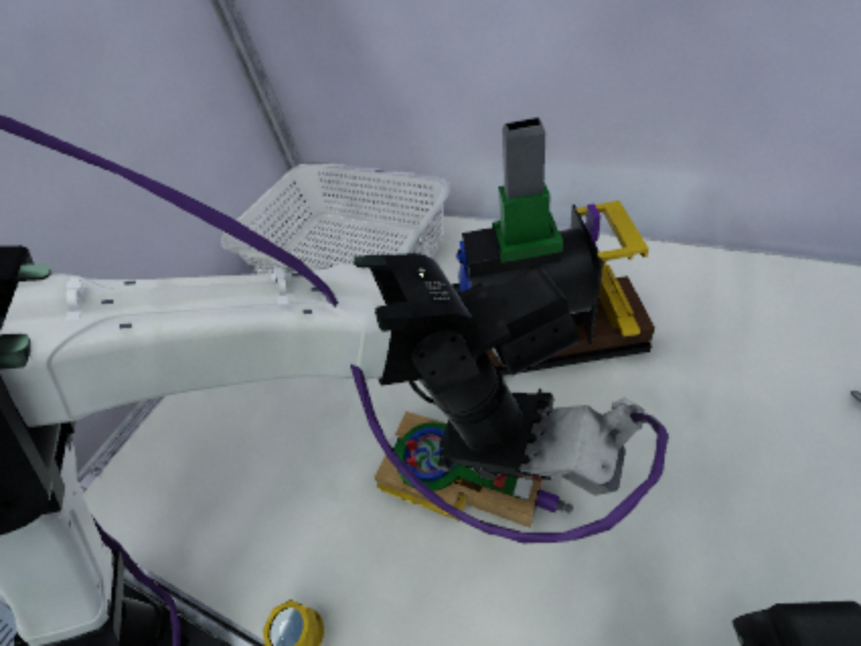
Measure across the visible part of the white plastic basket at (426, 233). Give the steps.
True size ≈ 35.5 cm
Edge pixels: (249, 208), (443, 231)
Size in the image = √((443 − 249)² + (231 − 208)²) = 195 px
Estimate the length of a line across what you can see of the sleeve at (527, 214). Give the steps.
True size ≈ 5.2 cm
Edge pixels: (500, 216), (548, 214)
Size in the image = √((548 − 500)² + (216 − 214)²) = 48 px
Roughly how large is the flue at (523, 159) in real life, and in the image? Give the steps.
True size ≈ 7.3 cm
Edge pixels: (523, 119), (523, 195)
Size in the image = 195 − 119 = 76 px
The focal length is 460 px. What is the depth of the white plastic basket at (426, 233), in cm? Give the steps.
Distance = focal length × true size / size in the image = 460 × 35.5 / 195 = 83.7 cm
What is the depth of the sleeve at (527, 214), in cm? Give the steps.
Distance = focal length × true size / size in the image = 460 × 5.2 / 48 = 49.8 cm
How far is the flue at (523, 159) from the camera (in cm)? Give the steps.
Distance = focal length × true size / size in the image = 460 × 7.3 / 76 = 44.2 cm
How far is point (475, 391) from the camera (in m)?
0.354
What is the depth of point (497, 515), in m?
0.524
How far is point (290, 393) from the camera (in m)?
0.691
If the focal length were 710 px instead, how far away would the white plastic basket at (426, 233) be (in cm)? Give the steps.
Distance = focal length × true size / size in the image = 710 × 35.5 / 195 = 129.3 cm
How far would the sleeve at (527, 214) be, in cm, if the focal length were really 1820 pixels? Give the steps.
Distance = focal length × true size / size in the image = 1820 × 5.2 / 48 = 197.2 cm
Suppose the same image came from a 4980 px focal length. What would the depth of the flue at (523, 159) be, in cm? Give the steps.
Distance = focal length × true size / size in the image = 4980 × 7.3 / 76 = 478.3 cm
